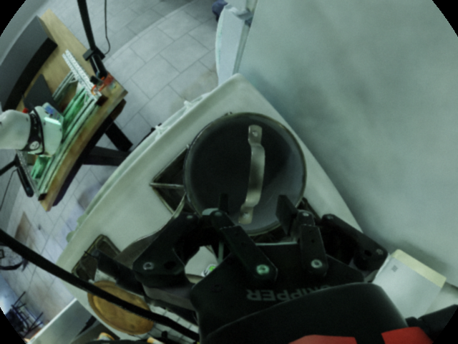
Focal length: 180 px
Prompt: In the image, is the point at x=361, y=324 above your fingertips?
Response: no

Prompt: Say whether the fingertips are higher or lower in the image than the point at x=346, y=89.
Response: lower

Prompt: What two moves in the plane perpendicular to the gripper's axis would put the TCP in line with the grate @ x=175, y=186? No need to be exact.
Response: left: 11 cm, then down: 4 cm

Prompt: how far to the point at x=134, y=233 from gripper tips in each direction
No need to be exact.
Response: left: 22 cm, then down: 15 cm, then forward: 15 cm

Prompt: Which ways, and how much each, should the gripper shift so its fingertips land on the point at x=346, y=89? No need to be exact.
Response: right: 14 cm, then up: 13 cm, then forward: 6 cm

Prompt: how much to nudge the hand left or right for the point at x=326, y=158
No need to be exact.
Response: right: 21 cm

